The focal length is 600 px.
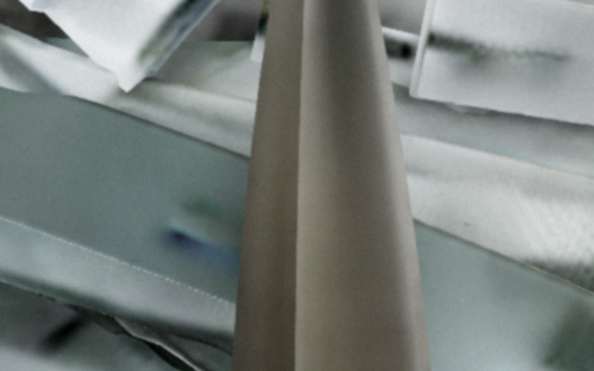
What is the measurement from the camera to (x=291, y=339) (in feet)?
0.256

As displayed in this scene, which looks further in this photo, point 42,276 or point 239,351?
point 42,276

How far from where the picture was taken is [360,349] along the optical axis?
2.94 inches

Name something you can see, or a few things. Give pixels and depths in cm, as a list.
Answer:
- light grey strip (535, 33): 13.8 cm

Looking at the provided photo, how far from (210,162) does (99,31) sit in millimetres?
39

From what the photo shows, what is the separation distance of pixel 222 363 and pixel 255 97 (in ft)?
0.220

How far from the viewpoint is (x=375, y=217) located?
0.077 meters

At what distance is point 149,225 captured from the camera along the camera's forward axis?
13.4 centimetres

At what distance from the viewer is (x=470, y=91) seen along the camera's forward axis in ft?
0.464

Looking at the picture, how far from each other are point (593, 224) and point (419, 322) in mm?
91

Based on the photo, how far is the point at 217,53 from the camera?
15.9 cm

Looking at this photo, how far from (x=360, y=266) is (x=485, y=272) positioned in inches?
2.26

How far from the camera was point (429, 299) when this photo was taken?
125 millimetres

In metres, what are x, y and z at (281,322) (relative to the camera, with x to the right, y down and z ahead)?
(-0.002, 0.017, 0.078)

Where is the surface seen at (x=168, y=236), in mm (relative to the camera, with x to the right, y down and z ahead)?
(-28, 11, 133)

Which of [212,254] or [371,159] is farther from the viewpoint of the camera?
[212,254]

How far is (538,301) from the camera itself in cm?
12.3

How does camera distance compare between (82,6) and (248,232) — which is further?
(82,6)
